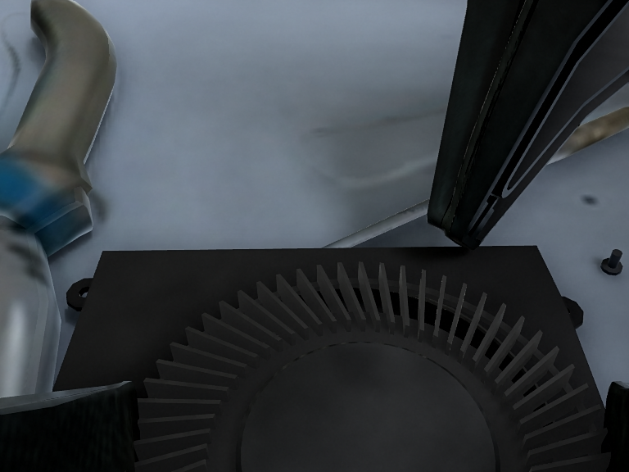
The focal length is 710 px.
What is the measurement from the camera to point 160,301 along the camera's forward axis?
0.126 m

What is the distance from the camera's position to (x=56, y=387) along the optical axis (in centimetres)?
11.4

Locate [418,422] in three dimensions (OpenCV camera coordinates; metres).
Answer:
(0.013, 0.022, 0.086)

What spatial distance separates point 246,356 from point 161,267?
0.143 feet

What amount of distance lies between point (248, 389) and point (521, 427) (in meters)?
0.034

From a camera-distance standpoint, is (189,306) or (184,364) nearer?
(184,364)

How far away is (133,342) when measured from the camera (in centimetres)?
12.0

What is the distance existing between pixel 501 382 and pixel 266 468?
0.032 meters

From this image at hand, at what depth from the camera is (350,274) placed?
0.129 meters

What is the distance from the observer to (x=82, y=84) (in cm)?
17.4

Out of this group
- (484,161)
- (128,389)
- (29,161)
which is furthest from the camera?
(29,161)

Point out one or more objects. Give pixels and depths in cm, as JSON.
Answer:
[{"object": "black round fan impeller", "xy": [247, 408], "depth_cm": 8.8}, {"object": "screw", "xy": [613, 262], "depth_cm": 14.2}]

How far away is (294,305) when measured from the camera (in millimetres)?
102

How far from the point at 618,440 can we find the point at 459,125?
2.12 inches

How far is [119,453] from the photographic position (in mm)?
74

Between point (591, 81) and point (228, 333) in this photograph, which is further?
point (591, 81)

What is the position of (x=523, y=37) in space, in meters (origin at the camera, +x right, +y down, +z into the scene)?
(0.031, -0.029, 0.105)

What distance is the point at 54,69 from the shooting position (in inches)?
7.04
